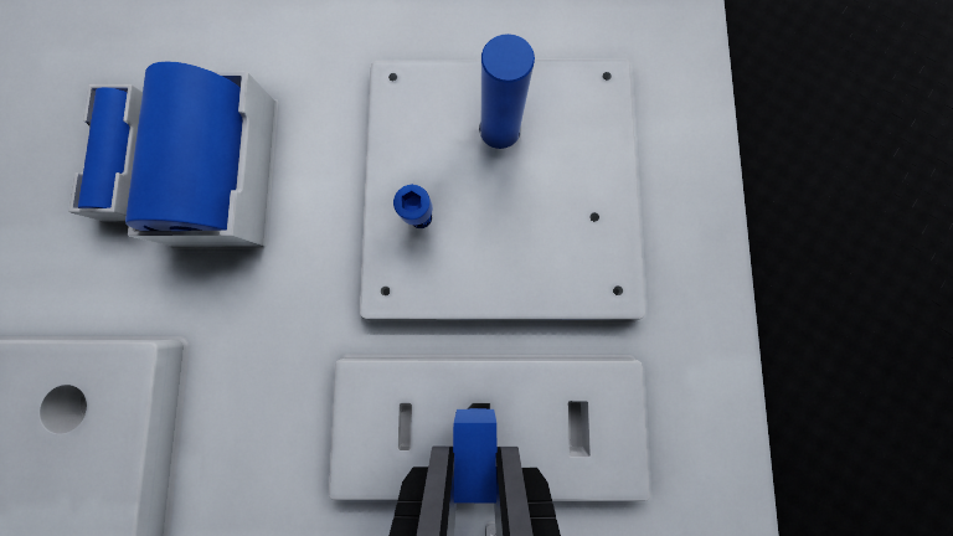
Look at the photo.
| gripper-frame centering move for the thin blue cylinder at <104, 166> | left: 146 millimetres, up: 87 millimetres |
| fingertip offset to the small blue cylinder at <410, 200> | left: 24 millimetres, up: 76 millimetres, forward: 51 millimetres |
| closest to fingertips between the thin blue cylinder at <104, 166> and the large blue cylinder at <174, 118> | the large blue cylinder |
